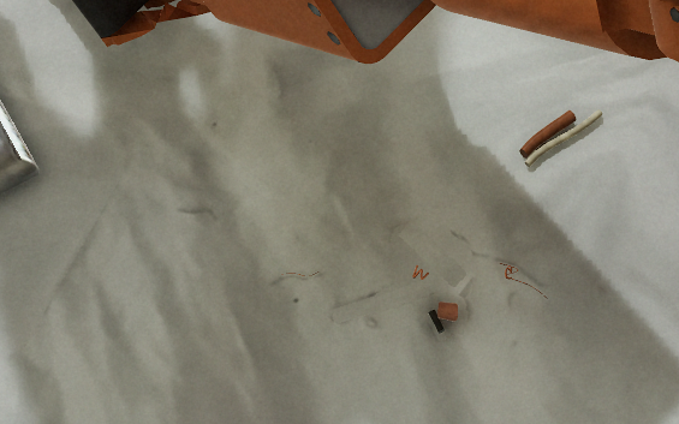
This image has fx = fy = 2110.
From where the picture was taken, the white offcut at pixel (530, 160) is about 74.5 centimetres away.
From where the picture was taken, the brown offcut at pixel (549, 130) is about 74.7 centimetres away.
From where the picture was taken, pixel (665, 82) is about 75.9 centimetres away.
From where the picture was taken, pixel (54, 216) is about 74.4 centimetres away.
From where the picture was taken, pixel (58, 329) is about 72.8 centimetres away.
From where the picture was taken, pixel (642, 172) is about 74.5 centimetres away.
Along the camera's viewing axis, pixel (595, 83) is 75.9 centimetres out.
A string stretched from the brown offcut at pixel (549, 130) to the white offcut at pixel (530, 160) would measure 1.3 centimetres.
